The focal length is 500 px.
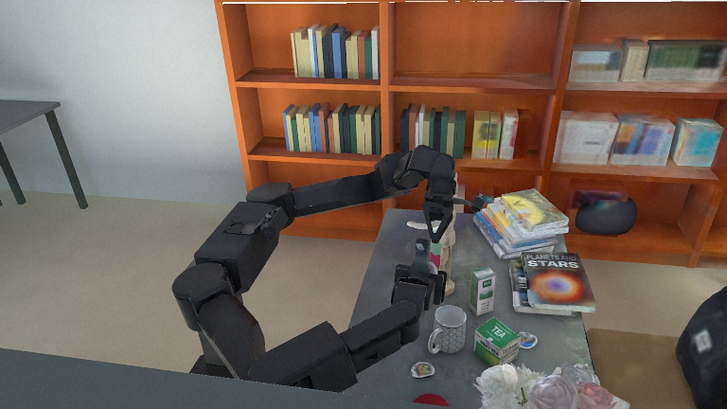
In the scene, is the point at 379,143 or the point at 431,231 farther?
the point at 379,143

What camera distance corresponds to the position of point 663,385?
1.521 m

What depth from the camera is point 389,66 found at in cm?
249.1

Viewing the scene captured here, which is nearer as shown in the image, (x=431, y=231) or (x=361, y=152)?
(x=431, y=231)

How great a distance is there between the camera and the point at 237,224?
1299 millimetres

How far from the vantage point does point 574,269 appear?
57.41 inches

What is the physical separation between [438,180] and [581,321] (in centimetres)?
57.1

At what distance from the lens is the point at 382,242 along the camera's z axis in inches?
66.79

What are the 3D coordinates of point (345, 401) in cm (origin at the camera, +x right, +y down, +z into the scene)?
(-2.4, 25.5, 65.2)

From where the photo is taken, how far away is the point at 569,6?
2.201 meters

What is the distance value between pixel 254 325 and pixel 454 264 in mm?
779

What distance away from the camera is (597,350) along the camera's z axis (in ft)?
5.415

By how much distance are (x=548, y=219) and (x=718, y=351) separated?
22.46 inches

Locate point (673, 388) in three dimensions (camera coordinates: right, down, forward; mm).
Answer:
(930, 552, 1511)

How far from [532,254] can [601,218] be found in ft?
4.620

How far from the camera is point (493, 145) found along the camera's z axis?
2.639m

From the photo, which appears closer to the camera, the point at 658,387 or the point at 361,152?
the point at 658,387
